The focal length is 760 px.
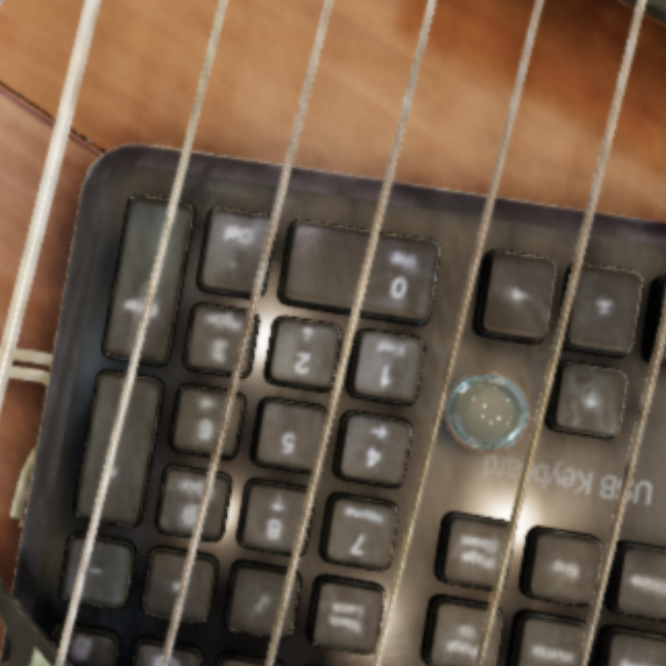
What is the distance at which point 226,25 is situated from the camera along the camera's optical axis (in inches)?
7.89

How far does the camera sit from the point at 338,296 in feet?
0.589

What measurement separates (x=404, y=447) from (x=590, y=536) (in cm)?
4.6

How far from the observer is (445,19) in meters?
0.211

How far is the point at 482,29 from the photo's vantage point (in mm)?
212

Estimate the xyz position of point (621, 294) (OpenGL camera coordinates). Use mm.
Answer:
(60, 6, -192)

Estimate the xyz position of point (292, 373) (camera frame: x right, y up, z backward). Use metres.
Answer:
(-0.011, -0.010, -0.174)

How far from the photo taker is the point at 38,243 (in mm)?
141

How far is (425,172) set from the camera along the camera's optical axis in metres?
0.206

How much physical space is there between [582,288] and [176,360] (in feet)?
0.301

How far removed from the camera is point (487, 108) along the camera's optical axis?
0.210 m

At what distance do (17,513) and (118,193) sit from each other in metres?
0.080

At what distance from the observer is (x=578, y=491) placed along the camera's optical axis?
18.5cm

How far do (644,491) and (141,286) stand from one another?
12.2cm
